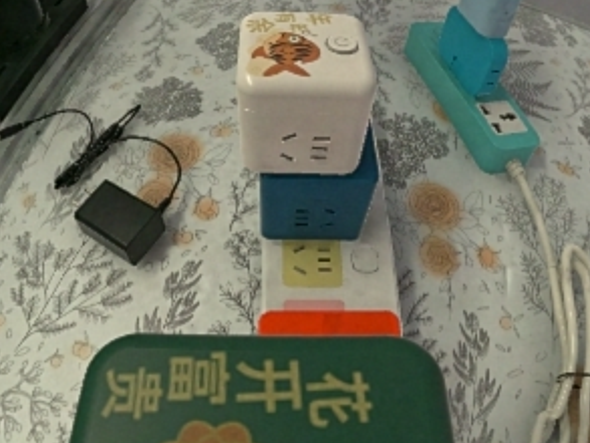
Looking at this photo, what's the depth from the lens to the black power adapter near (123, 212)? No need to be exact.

About 29 centimetres.

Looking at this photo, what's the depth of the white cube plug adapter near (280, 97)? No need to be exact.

About 18 centimetres.

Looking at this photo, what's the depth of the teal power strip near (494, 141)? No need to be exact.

About 33 centimetres.

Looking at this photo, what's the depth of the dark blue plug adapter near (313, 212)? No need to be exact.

About 25 centimetres.

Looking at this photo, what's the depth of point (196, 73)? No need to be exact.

About 40 centimetres.

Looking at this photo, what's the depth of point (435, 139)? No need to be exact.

About 37 centimetres.

